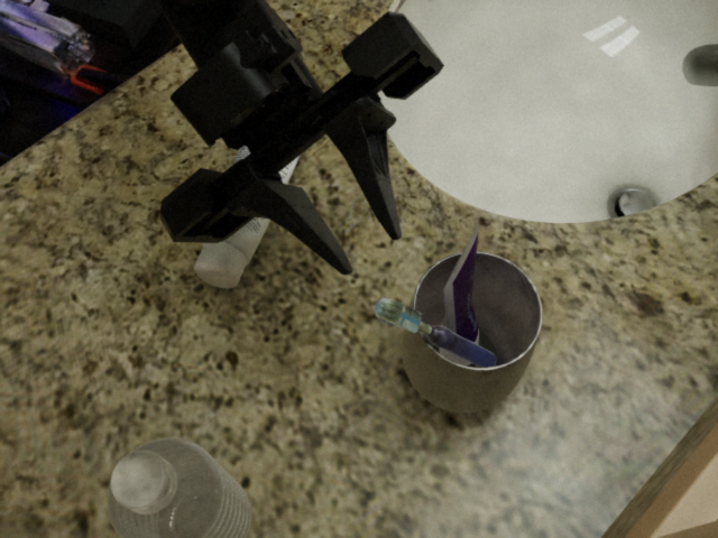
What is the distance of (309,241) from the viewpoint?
0.418 meters

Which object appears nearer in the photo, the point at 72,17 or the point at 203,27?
the point at 203,27

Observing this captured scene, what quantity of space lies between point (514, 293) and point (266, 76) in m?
0.220

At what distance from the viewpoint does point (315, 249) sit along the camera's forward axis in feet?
1.371

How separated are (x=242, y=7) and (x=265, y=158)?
0.088 m

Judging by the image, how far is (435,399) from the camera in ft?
1.582

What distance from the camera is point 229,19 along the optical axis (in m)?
0.415

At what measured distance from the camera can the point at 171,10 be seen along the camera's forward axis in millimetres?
432

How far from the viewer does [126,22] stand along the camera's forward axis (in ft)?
2.543

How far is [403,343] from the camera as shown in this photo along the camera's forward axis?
1.594ft

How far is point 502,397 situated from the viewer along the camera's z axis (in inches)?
18.82

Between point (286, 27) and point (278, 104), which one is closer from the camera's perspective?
point (286, 27)

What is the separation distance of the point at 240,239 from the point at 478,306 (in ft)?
0.608

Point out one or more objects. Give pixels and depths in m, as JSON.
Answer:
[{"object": "small tube", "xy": [458, 286], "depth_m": 0.449}]

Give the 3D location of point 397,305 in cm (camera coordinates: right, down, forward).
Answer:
(2.0, 1.8, 36.3)

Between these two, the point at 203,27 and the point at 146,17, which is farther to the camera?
the point at 146,17

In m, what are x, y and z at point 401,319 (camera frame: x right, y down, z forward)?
(0.022, 0.026, 0.367)

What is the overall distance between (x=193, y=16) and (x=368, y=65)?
0.117m
